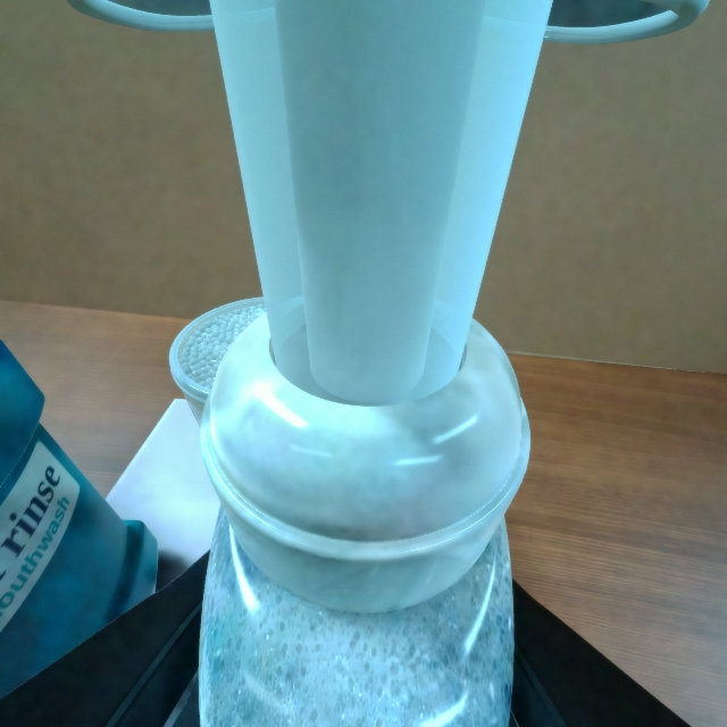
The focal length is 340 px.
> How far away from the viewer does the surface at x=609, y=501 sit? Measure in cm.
28.6 cm
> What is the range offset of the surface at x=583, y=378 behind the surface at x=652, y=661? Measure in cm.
20.0 cm
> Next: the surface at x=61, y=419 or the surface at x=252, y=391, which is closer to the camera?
The surface at x=252, y=391
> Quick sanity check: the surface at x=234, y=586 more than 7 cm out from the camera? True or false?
False
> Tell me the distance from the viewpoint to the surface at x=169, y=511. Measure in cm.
17.6 cm
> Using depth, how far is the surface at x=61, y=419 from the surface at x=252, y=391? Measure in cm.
42.4 cm
